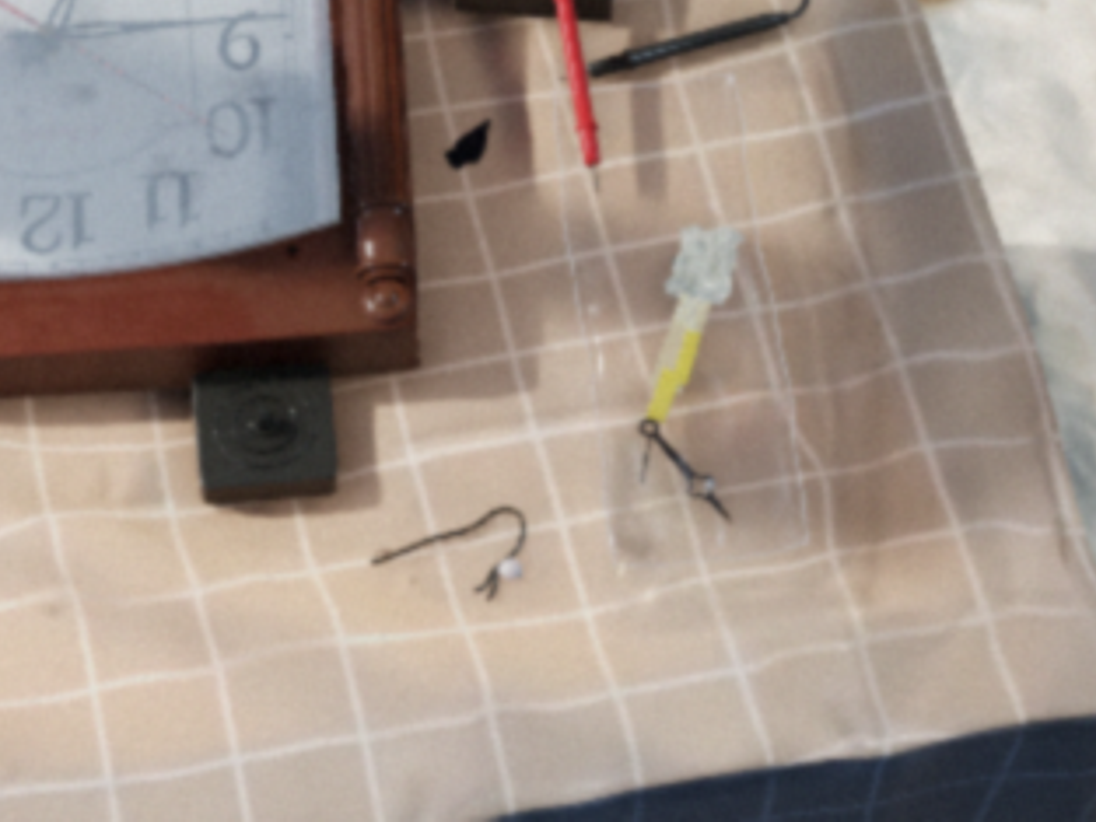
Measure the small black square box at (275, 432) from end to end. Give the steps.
True span ≈ 5.7 cm
Edges: (196, 439), (335, 427)
Apparent span = sqrt((335 - 196)^2 + (439 - 427)^2) = 140 px
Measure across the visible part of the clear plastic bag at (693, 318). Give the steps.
True span ≈ 7.8 cm
Edges: (584, 334), (773, 307)
Apparent span = sqrt((773 - 584)^2 + (334 - 307)^2) = 191 px
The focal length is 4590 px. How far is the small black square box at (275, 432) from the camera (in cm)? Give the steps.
Distance from the camera = focal length * true span / apparent span = 4590 * 5.7 / 140 = 186.9 cm
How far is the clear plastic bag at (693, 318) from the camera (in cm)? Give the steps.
Distance from the camera = focal length * true span / apparent span = 4590 * 7.8 / 191 = 187.4 cm
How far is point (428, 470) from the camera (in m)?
1.867
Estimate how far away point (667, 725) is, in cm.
178.8
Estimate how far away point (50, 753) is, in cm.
180.0
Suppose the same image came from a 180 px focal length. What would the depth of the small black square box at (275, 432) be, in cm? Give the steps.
Distance from the camera = focal length * true span / apparent span = 180 * 5.7 / 140 = 7.3 cm
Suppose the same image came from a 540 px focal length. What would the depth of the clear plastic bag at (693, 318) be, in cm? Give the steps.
Distance from the camera = focal length * true span / apparent span = 540 * 7.8 / 191 = 22.1 cm
